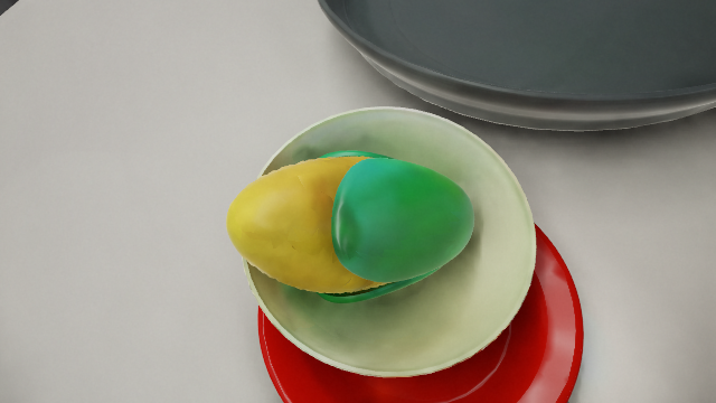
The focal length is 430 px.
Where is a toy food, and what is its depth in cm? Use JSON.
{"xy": [347, 227], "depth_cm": 9.5}
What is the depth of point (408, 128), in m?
0.142
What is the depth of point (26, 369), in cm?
15.7
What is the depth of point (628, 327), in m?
0.136
